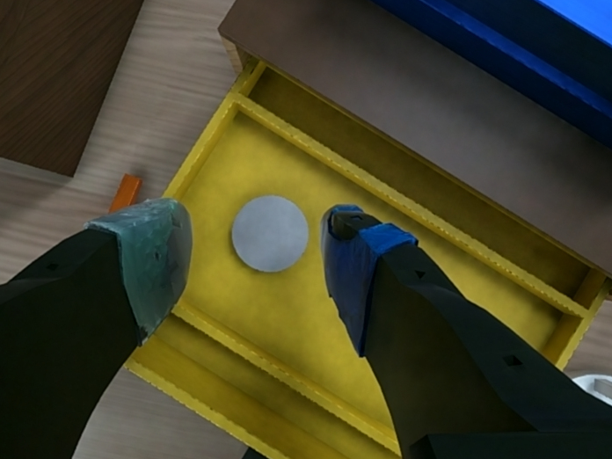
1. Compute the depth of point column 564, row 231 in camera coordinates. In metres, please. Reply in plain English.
Point column 564, row 231 sits 0.122 metres from the camera.
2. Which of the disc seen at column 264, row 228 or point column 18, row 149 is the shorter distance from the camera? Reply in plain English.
Of the disc seen at column 264, row 228 and point column 18, row 149, the camera is closer to the disc seen at column 264, row 228.
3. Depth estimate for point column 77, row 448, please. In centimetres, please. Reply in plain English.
Seen from the camera, point column 77, row 448 lies at a depth of 23.1 centimetres.
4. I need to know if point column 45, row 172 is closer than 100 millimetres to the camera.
no
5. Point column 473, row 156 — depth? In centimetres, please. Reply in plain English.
From the viewpoint of this photo, point column 473, row 156 is 12.2 centimetres away.
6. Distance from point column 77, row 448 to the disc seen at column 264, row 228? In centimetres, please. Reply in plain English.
The vector from the disc seen at column 264, row 228 to point column 77, row 448 has a length of 16.9 centimetres.
